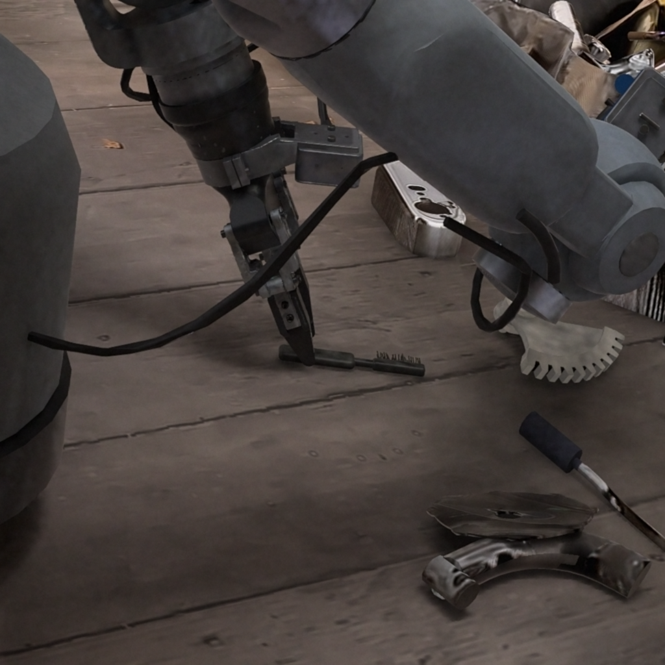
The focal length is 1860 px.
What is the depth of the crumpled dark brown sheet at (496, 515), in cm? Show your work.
True size ≈ 9.4 cm
Edges: (426, 512), (591, 520)
Size in the image = sqrt((591 - 426)^2 + (520 - 512)^2) = 165 px
Depth = focal length * true size / size in the image = 1860 * 9.4 / 165 = 106.0 cm
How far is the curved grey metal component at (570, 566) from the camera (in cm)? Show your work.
True size ≈ 13.3 cm
Edges: (422, 577), (651, 561)
Size in the image = sqrt((651 - 422)^2 + (577 - 561)^2) = 230 px
Depth = focal length * true size / size in the image = 1860 * 13.3 / 230 = 107.6 cm
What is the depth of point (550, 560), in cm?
105.0
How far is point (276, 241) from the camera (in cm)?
118.4
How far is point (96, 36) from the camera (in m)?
1.142
